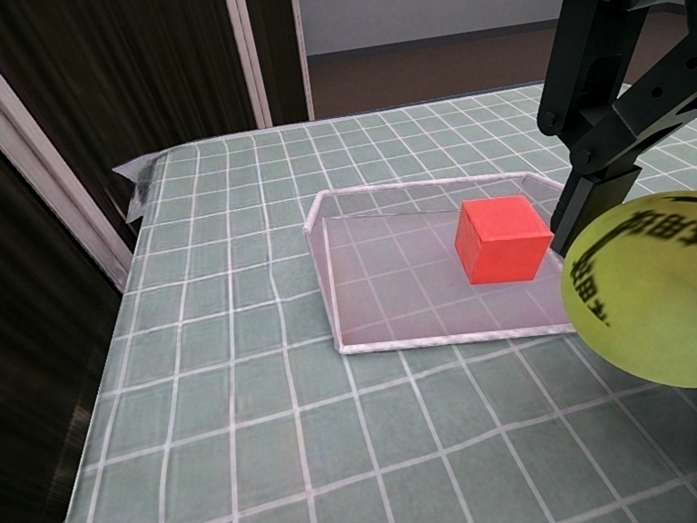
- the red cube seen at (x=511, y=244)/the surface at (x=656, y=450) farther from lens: The red cube seen at (x=511, y=244).
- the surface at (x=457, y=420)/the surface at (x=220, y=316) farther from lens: The surface at (x=220, y=316).
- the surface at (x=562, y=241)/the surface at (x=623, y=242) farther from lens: The surface at (x=562, y=241).
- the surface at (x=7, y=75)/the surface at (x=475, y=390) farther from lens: The surface at (x=7, y=75).
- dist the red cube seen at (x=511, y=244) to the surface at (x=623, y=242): 5.7 inches.
